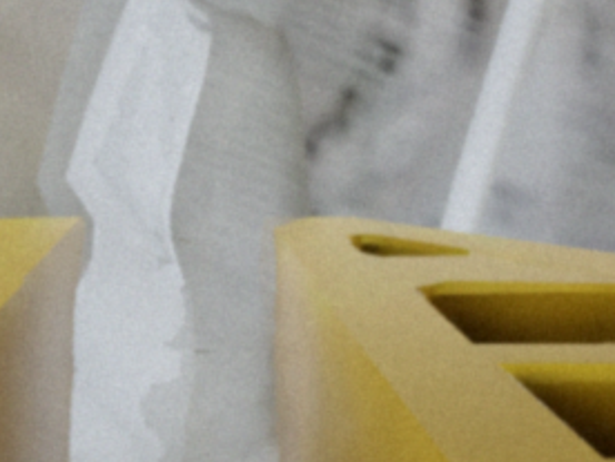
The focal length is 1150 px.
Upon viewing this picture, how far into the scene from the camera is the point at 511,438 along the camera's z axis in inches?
1.22

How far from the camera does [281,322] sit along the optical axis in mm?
62

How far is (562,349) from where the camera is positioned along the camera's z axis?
0.040 metres

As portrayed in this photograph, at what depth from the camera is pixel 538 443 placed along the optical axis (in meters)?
0.031

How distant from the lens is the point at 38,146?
12.5 centimetres

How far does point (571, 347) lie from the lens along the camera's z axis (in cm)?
4.0

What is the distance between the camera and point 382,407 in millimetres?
37
